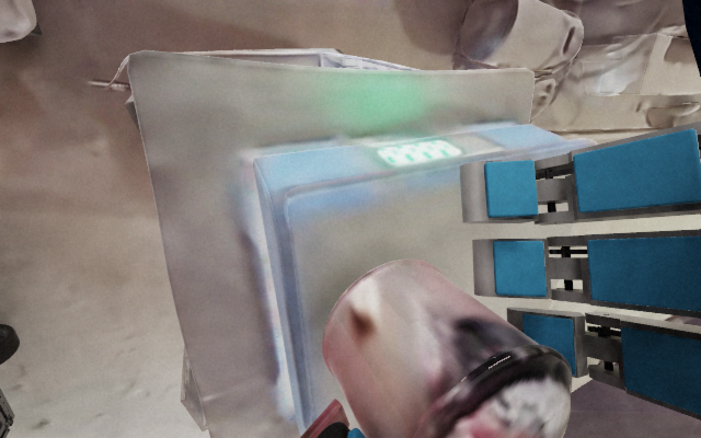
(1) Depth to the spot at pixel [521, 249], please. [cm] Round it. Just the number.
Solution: 13
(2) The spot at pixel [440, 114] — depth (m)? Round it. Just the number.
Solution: 0.23
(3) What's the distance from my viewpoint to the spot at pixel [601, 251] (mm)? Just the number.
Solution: 111
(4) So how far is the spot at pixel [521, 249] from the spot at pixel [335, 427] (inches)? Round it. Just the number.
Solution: 4
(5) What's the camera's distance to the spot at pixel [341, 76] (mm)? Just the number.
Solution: 188
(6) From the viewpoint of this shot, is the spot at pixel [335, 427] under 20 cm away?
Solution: Yes.
